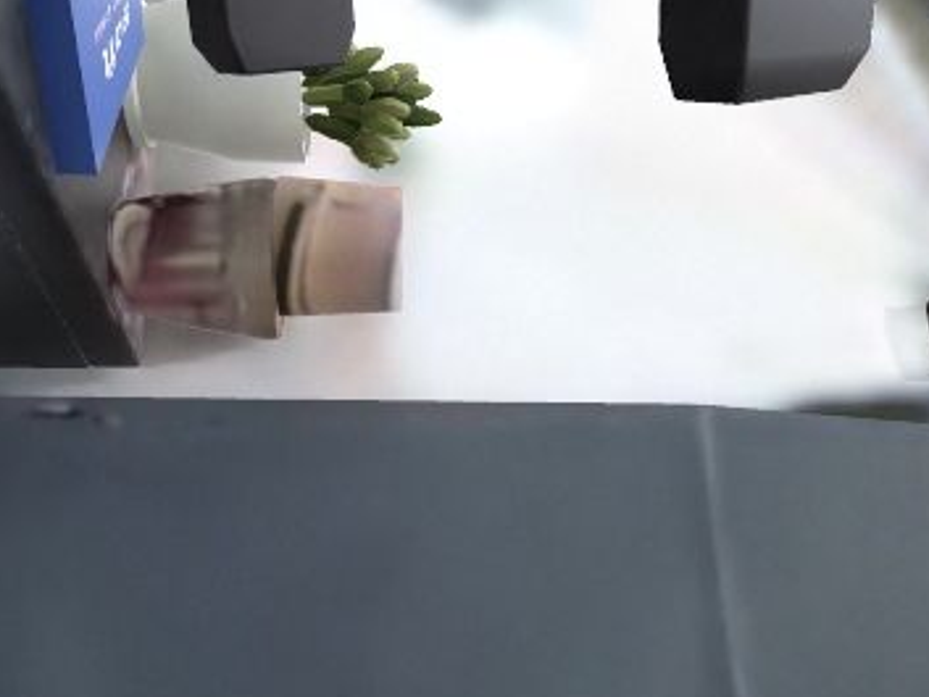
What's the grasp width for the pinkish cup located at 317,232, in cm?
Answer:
roughly 5.0 centimeters
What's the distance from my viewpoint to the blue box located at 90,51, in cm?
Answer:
roughly 36.9 centimeters
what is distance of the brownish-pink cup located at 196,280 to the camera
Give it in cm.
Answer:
roughly 45.2 centimeters
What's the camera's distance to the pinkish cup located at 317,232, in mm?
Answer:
roughly 461 millimeters
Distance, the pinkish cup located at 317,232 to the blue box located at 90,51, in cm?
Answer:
roughly 11.4 centimeters
